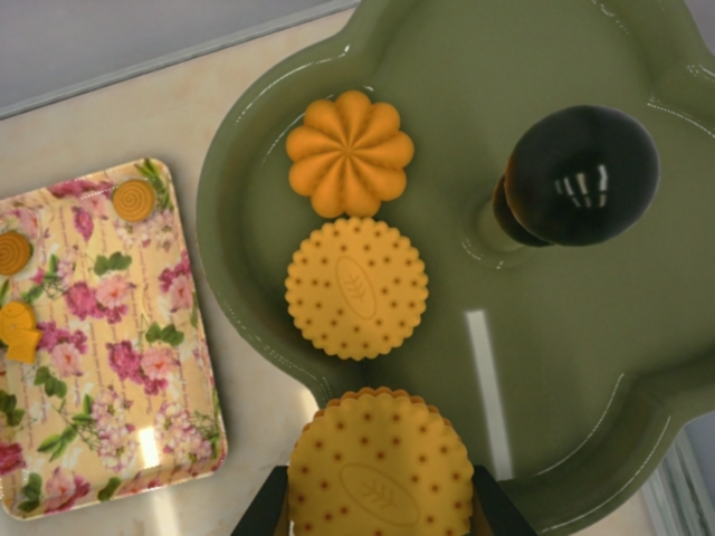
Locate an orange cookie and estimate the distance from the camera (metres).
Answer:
(339, 178), 0.154 metres

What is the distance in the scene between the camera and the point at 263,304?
0.156 metres

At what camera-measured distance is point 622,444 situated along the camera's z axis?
14.6 centimetres

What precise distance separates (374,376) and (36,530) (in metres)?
0.446

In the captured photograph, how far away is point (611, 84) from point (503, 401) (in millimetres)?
117

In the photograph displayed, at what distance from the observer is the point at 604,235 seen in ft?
0.285

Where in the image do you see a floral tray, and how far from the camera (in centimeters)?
(124, 388), 42.1 centimeters

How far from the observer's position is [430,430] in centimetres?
11.0

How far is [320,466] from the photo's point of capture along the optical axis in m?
0.110

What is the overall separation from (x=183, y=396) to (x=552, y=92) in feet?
1.266

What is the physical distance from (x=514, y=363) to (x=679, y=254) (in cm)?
6.8

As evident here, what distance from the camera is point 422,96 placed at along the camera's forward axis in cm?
16.1

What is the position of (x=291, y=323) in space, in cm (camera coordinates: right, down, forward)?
(-2.3, 1.9, 15.8)

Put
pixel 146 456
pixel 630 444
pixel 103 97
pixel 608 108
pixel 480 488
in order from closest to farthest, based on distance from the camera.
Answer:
pixel 608 108
pixel 480 488
pixel 630 444
pixel 146 456
pixel 103 97

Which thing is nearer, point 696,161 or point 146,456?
point 696,161

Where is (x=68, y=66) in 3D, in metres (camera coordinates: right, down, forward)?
(-0.286, -0.200, 0.451)

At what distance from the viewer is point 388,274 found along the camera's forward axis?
14.8cm

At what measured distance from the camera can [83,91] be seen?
479 mm

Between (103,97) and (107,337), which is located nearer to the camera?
(107,337)

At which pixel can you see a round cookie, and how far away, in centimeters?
(344, 280), 14.8 centimeters
